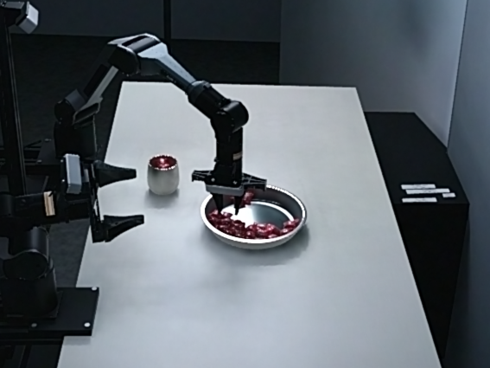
measured depth of the small steel cup (feet):
6.4
